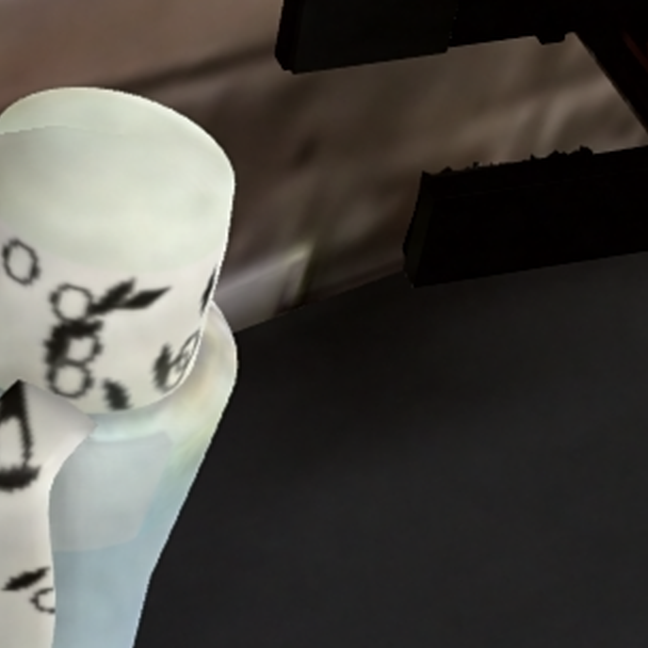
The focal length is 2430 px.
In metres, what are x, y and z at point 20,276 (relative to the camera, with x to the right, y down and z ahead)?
(-0.072, -0.011, 0.577)

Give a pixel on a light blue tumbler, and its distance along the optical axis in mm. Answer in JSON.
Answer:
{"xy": [35, 578], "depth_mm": 601}

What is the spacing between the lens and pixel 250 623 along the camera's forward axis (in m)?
0.794

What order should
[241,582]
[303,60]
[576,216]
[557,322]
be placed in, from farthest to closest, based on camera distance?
1. [557,322]
2. [241,582]
3. [303,60]
4. [576,216]

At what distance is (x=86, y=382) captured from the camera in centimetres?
59.1

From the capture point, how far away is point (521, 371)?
3.073 ft

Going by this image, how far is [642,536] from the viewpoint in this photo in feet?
2.887

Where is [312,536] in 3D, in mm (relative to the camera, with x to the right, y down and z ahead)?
(-4, 73, 834)

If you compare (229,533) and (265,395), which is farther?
(265,395)

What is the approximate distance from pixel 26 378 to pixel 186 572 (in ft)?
0.739

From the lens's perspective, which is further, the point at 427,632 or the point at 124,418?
the point at 427,632

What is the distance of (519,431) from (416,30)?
0.974 feet

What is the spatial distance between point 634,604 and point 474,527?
6.2 centimetres

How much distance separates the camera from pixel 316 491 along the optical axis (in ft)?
2.797

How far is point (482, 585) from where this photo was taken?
0.838m

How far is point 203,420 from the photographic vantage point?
61.1 centimetres

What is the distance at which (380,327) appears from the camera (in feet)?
3.068

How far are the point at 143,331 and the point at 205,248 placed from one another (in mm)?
25
